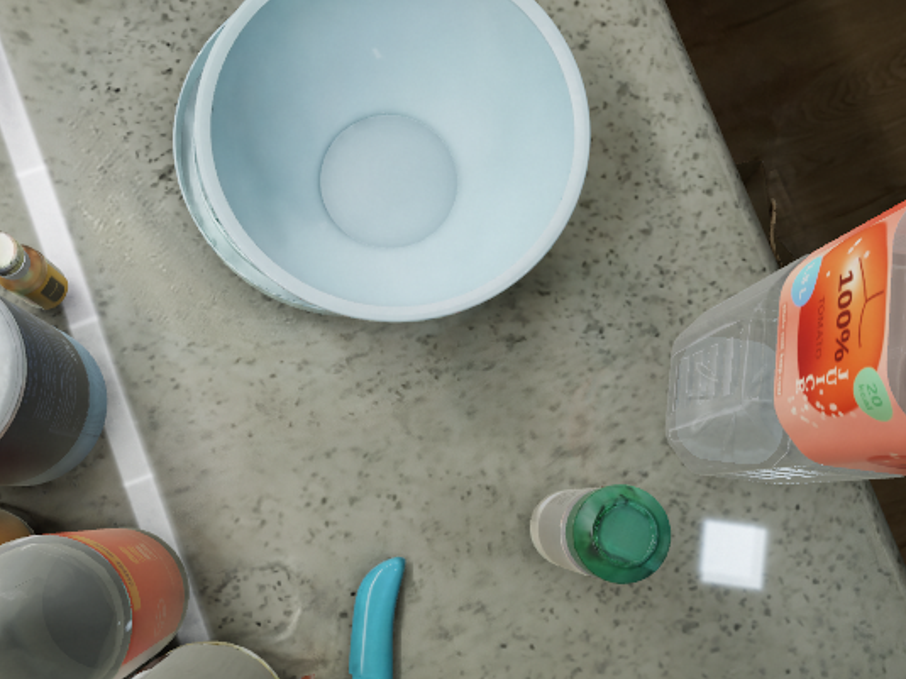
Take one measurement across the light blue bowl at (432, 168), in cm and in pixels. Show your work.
Actual size ≈ 18.3 cm
Edge pixels: (194, 147), (589, 147)
Size in the image = 589 − 194 = 395 px
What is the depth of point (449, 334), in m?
0.530
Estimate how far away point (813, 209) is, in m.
1.447
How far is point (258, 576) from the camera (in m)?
0.508
